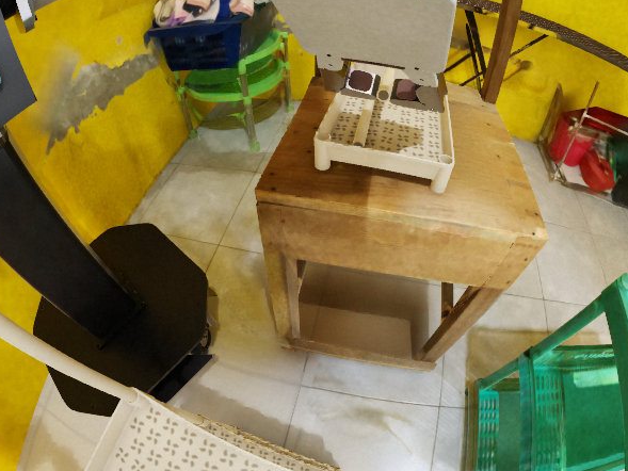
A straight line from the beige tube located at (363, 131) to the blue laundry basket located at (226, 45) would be 88.7cm long.
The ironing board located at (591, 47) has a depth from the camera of 78.8cm.
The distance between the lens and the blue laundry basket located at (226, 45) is 102.1cm.
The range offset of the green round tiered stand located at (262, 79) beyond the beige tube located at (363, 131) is 95.5cm.
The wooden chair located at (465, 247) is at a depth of 42.0cm.
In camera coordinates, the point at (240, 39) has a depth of 100.0cm.
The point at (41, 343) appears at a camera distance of 18.1cm.
